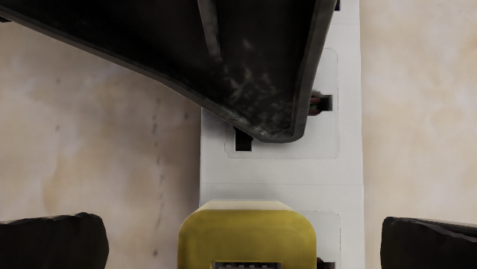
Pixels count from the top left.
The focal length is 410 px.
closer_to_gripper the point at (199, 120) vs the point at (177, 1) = the point at (177, 1)
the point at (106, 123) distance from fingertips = 3.6 in
